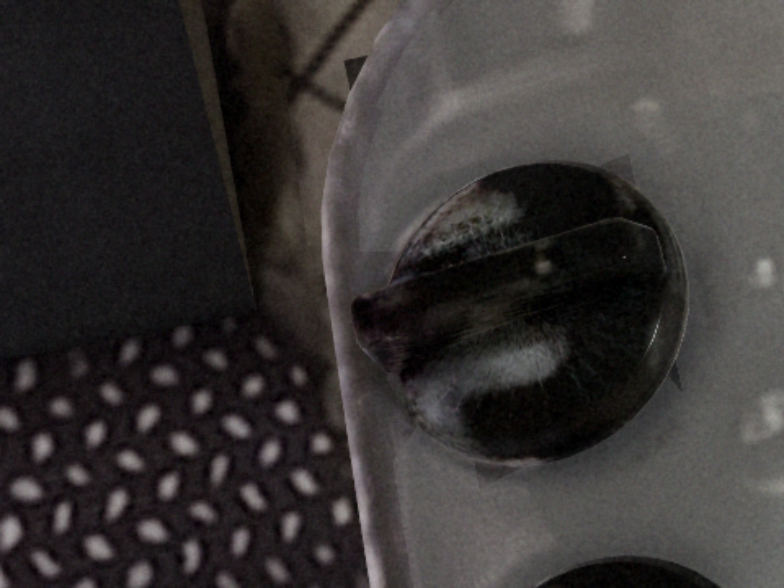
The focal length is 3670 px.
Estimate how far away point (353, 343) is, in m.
0.53
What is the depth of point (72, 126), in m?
1.35
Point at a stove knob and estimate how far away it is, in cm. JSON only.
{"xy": [574, 314], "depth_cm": 51.4}
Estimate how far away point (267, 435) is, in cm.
148.0
